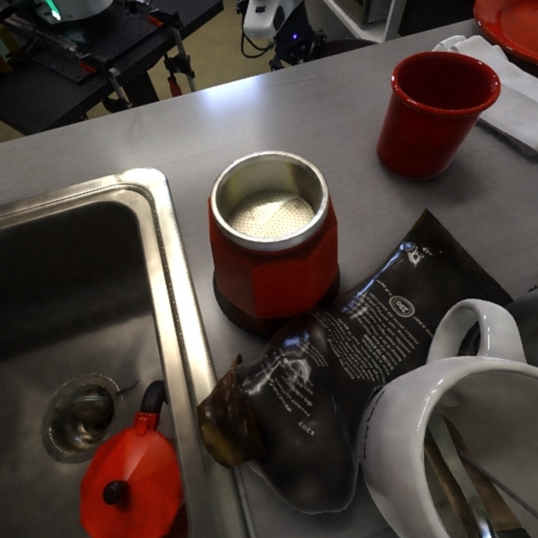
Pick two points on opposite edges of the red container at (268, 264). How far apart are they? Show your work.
Real span ≈ 8.8 cm
Edge pixels: (214, 268), (337, 261)
Span in the image = √((337 - 214)² + (268 - 261)²) = 123 px
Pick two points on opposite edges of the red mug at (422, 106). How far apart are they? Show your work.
Real span ≈ 8.9 cm
Edge pixels: (390, 82), (466, 138)
Span in the image = √((466 - 390)² + (138 - 82)²) = 94 px
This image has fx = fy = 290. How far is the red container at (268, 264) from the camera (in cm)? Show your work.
Distance = focal length × real span / span in the image = 290 × 8.8 / 123 = 20.7 cm
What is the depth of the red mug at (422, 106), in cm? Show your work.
Distance = focal length × real span / span in the image = 290 × 8.9 / 94 = 27.5 cm
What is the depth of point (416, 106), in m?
0.251
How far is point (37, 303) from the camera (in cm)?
44.9
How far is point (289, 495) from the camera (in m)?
0.168
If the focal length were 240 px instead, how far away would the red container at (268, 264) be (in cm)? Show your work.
Distance = focal length × real span / span in the image = 240 × 8.8 / 123 = 17.2 cm
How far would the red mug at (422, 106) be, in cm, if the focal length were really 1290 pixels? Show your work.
Distance = focal length × real span / span in the image = 1290 × 8.9 / 94 = 122.1 cm
